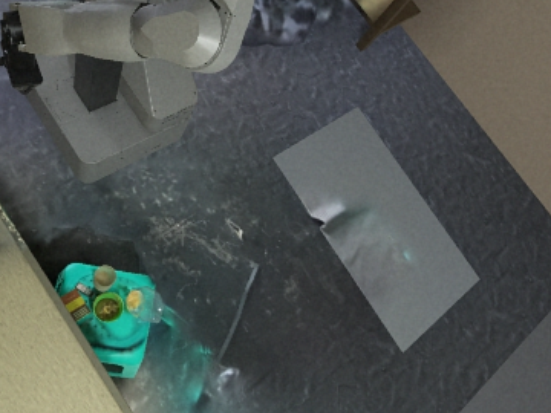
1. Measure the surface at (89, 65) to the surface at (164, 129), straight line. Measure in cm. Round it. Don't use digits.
Forty centimetres
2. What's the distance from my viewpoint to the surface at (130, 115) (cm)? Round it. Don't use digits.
One hundred eighty-six centimetres
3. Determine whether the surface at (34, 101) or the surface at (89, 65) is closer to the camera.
The surface at (89, 65)
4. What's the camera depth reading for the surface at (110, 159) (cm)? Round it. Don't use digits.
One hundred eighty-one centimetres
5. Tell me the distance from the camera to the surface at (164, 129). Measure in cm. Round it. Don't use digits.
One hundred ninety centimetres
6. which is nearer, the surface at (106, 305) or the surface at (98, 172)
The surface at (106, 305)
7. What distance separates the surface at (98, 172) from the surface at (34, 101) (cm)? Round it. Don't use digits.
Thirty-seven centimetres
